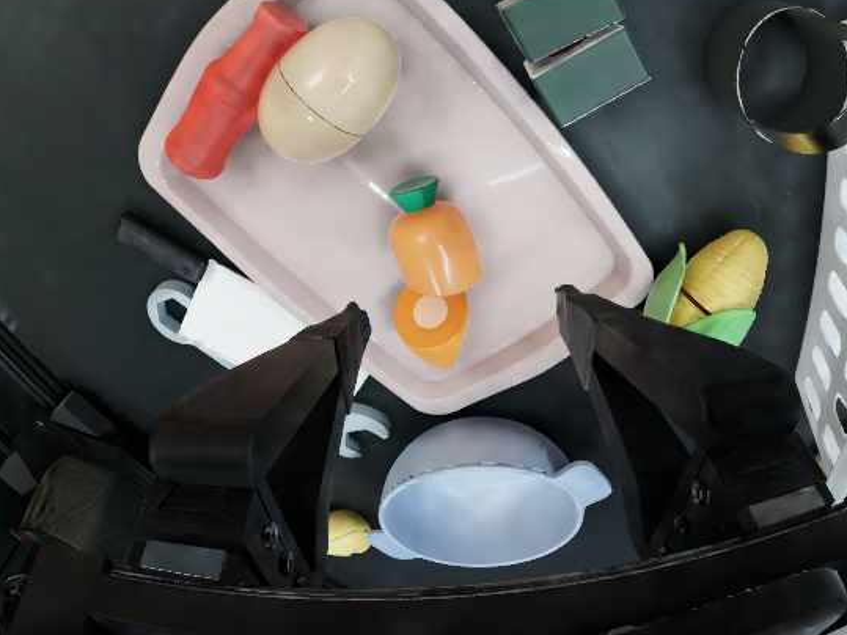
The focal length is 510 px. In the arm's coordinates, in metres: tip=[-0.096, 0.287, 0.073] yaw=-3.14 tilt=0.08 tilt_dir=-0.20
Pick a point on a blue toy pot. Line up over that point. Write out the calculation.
Blue toy pot: at (539, 503)
Going straight down, the gripper lands at: (465, 193)
Error right in the picture: about 0.045 m
Error up in the picture: about -0.211 m
Picture right, in the arm's axes = (cos(yaw), sin(yaw)) = (cos(-3.14), sin(-3.14)) = (-1.000, -0.002)
Picture up, in the arm's axes = (-sin(yaw), cos(yaw)) = (0.002, -1.000)
Move = error right * picture right + error up * picture up = 0.045 * (-1.000, -0.002) + (-0.211) * (0.002, -1.000) = (-0.045, 0.211) m
Goal = tip + move = (-0.096, 0.287) + (-0.045, 0.211) = (-0.141, 0.498) m
Distance to move = sqrt((-0.045)^2 + 0.211^2) = 0.216 m
Lined up to begin with (within 0.02 m)? 0.216 >= 0.02, so no
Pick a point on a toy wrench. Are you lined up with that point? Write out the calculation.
Toy wrench: at (161, 291)
Going straight down, the gripper lands at: (465, 193)
Error right in the picture: about -0.164 m
Error up in the picture: about -0.045 m
Picture right, in the arm's axes = (cos(yaw), sin(yaw)) = (cos(-3.14), sin(-3.14)) = (-1.000, -0.002)
Picture up, in the arm's axes = (-sin(yaw), cos(yaw)) = (0.002, -1.000)
Move = error right * picture right + error up * picture up = -0.164 * (-1.000, -0.002) + (-0.045) * (0.002, -1.000) = (0.164, 0.045) m
Goal = tip + move = (-0.096, 0.287) + (0.164, 0.045) = (0.068, 0.332) m
Distance to move = sqrt(0.164^2 + 0.045^2) = 0.170 m
Lined up (within 0.02 m)? 0.170 >= 0.02, so no
